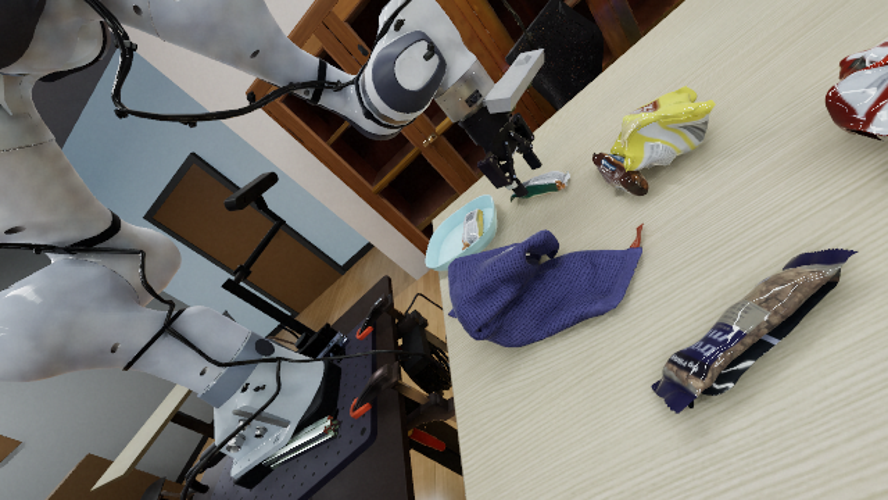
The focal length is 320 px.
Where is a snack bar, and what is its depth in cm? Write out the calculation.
Position in the image: (705, 374)
Endpoints: (664, 402), (847, 248)
Span in the image = √((847 - 664)² + (402 - 248)²) = 239 px
Real span ≈ 16.4 cm
Depth = focal length × real span / span in the image = 320 × 16.4 / 239 = 22.0 cm
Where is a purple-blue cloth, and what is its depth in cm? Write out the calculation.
Position in the image: (482, 286)
Endpoints: (449, 315), (642, 253)
Span in the image = √((642 - 449)² + (315 - 253)²) = 203 px
Real span ≈ 23.5 cm
Depth = focal length × real span / span in the image = 320 × 23.5 / 203 = 37.0 cm
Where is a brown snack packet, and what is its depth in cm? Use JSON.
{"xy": [636, 188], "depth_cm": 41.3}
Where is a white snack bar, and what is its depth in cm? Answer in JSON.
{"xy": [533, 186], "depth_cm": 59.3}
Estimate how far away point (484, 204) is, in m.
0.72
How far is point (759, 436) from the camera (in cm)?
20.9
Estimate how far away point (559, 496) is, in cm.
26.3
